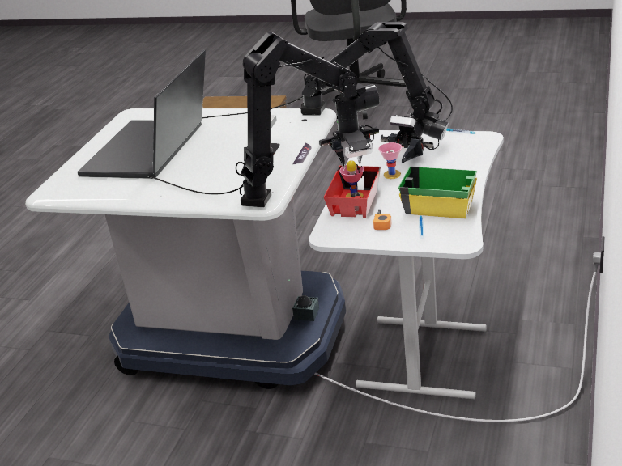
**At what distance from the camera does the green crate at x=419, y=177 appear? Tell me briefly.**
From the viewpoint of this photo, the green crate at x=419, y=177 is 2.36m away.

**In this picture, how far from the camera is the pink lamp shade at x=397, y=152? Tell me briefly.**
From the viewpoint of this photo, the pink lamp shade at x=397, y=152 is 2.45m away.

**camera to the spot at pixel x=89, y=296 distance pls
Tell me briefly.**
Along the camera's viewing axis, the spot at pixel x=89, y=296 is 3.35m out.

**How far from the camera would you say the laptop computer at x=138, y=151 is? Tell me briefly.**
From the lens, the laptop computer at x=138, y=151 is about 2.61m away.

**What distance is the yellow crate at x=461, y=204 from the camera at? Tell me briefly.**
The yellow crate at x=461, y=204 appears at a camera distance of 2.23m.

**what is distance of the red crate at x=342, y=188 to the camera
Tell me briefly.**
The camera is separated from the red crate at x=342, y=188 by 2.46m.

